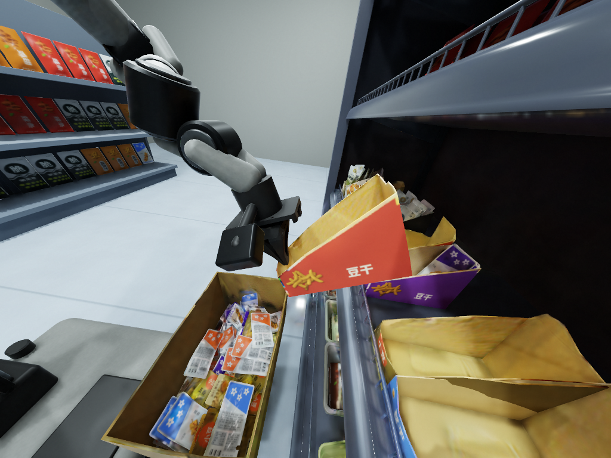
Input: How far back from the lens is the red display box at (363, 237) in cm? Return JSON.
Output: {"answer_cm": 21.2}
Input: The point at (148, 391) is how far from the brown cardboard box at (231, 289) in cm? Return JSON.
Output: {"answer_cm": 29.0}
Input: Give the depth of the blue packet at (188, 412) relative to the camera. Measure in cm. Return JSON.
Output: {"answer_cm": 39.7}
Input: Checking: how far is the blue packet at (188, 412) from the red display box at (363, 237) in cm? Return JSON.
Output: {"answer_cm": 54.7}
Input: Give me the range from the camera to the brown cardboard box at (231, 289). Measure in cm. Return JSON.
Output: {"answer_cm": 61.9}
Input: Please report how much more distance separates the camera from the point at (468, 19) than from the point at (53, 370). Measure in cm. Return JSON.
Output: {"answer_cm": 14.8}
Input: Can you tell how far the point at (460, 342) is from the camera in cm? Return JSON.
Output: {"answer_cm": 28.5}
